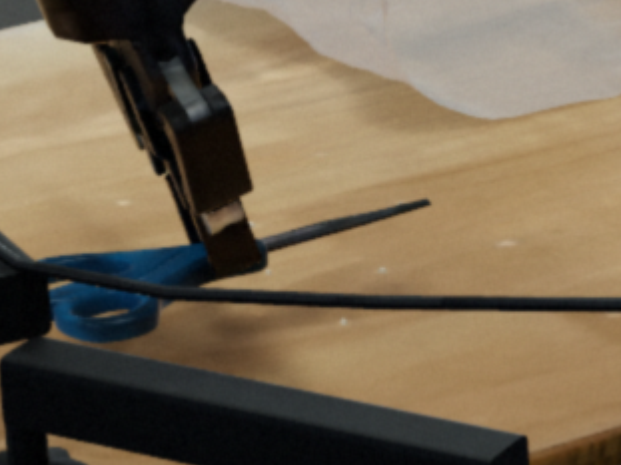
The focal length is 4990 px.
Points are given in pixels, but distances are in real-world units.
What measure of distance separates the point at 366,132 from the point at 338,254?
0.153 metres

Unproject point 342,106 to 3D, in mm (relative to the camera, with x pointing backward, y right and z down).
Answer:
(-2450, 16, -62)

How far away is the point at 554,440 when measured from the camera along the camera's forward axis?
81.66 inches

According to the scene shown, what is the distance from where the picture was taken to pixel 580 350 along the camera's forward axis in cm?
215.9

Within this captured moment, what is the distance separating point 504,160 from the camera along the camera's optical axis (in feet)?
7.780

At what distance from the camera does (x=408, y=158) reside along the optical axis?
2.380 m

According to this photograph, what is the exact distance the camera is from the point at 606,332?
85.64 inches

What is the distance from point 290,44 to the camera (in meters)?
2.536

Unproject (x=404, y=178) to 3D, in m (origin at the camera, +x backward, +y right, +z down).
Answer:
(-2.357, 0.044, -0.025)

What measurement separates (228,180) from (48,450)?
444 millimetres

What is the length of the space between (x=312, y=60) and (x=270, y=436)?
0.937 meters

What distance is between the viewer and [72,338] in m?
2.201

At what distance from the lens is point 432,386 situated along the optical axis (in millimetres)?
2132

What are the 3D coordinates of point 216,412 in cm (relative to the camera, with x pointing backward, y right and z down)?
(-159.7, -3.0, 5.7)

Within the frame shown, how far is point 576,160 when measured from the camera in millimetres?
2366

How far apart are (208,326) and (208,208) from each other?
103 millimetres
